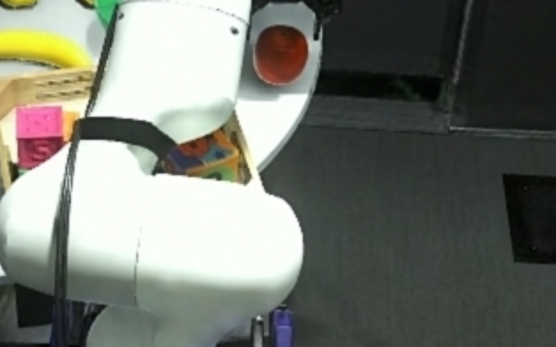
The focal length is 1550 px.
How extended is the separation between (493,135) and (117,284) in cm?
193.4

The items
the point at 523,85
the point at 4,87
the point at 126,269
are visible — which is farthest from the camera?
the point at 523,85

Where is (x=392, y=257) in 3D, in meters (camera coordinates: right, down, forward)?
(0.210, 0.155, 2.852)

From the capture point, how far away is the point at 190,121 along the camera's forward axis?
1.27 meters

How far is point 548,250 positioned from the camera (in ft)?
9.48

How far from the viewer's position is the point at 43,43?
80.41 inches

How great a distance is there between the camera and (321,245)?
9.393ft

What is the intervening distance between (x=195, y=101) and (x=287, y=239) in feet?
0.44

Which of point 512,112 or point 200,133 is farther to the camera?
point 512,112

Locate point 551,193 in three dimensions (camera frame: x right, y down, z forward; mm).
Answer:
(531, 40, 2998)

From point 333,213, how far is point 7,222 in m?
1.70

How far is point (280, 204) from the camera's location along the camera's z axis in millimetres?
1265

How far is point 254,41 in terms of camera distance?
213.1 centimetres

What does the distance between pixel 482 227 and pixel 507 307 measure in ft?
0.65

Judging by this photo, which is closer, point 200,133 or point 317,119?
point 200,133

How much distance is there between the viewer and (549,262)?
2.86 meters

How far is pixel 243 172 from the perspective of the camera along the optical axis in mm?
1904
